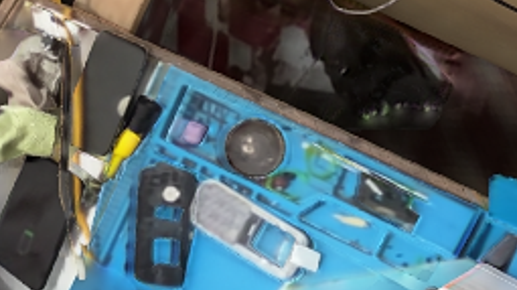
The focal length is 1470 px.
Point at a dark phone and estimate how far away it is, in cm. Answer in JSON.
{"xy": [29, 250], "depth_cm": 145.0}
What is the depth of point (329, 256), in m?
1.396
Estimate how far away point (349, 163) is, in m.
1.386
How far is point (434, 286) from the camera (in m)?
1.365
